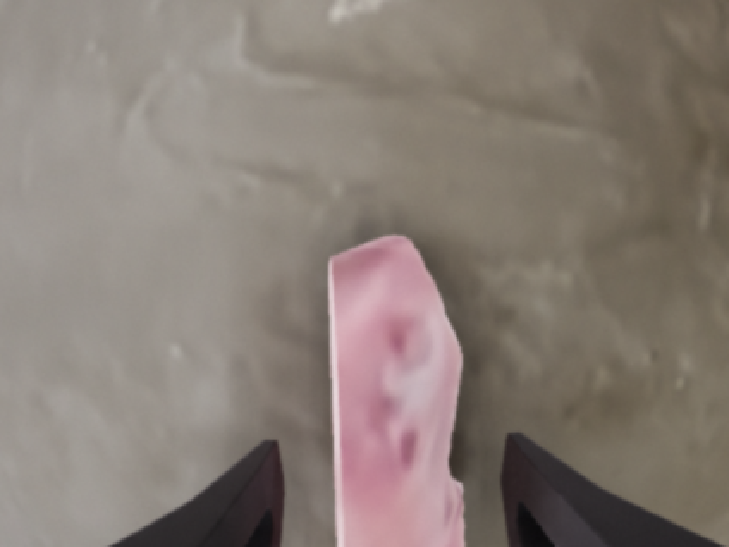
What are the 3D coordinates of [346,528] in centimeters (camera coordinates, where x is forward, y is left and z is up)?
(7.8, 0.3, -3.9)

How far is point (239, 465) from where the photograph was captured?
9.2 centimetres

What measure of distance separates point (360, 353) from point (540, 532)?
51 millimetres

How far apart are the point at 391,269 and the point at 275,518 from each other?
0.178ft

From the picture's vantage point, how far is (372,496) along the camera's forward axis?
0.082m

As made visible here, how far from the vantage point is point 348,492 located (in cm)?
7.8

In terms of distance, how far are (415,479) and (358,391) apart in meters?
0.023

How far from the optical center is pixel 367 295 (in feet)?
0.299

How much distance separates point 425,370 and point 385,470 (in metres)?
0.019

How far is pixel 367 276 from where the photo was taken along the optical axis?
0.094 m

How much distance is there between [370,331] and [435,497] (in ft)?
0.123

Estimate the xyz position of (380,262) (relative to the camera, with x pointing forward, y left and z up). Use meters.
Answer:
(0.096, -0.003, 0.002)

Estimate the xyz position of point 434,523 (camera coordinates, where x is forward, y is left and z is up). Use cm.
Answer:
(9.6, -1.3, -4.7)

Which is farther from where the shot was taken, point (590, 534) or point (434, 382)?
point (434, 382)

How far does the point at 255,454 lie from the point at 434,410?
34 millimetres

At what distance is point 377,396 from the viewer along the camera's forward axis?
0.086m

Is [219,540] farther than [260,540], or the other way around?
[260,540]

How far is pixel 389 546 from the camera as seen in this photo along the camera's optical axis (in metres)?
0.084

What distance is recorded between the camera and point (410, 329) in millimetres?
91

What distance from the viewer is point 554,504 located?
0.251ft
